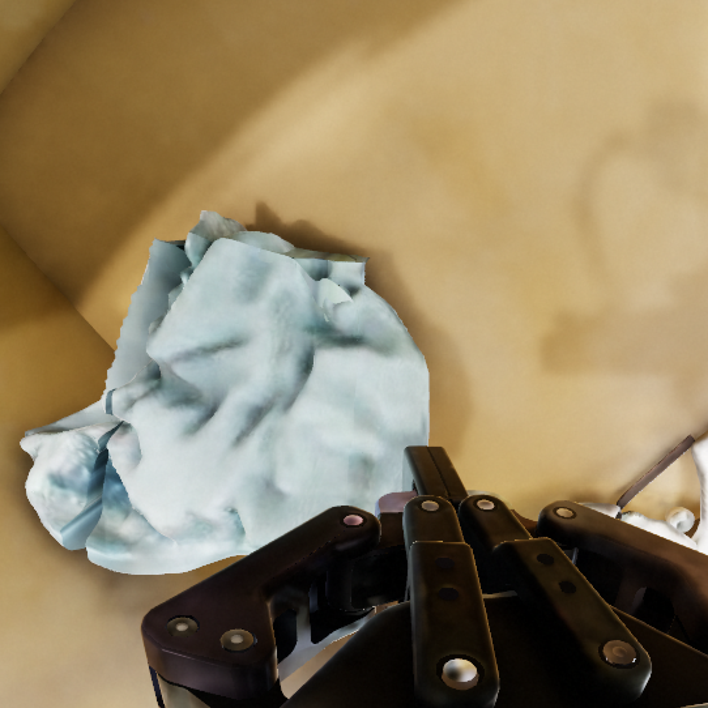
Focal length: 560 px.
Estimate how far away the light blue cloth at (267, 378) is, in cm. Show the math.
True size: about 15.8 cm
Endpoints: (137, 574), (351, 254)
Size in the image = sqrt((351 - 137)^2 + (574 - 254)^2) = 385 px
Distance = focal length * true size / size in the image = 560 * 15.8 / 385 = 23.0 cm
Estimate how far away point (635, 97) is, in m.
0.183
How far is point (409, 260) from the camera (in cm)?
24.1
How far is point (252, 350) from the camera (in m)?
0.212
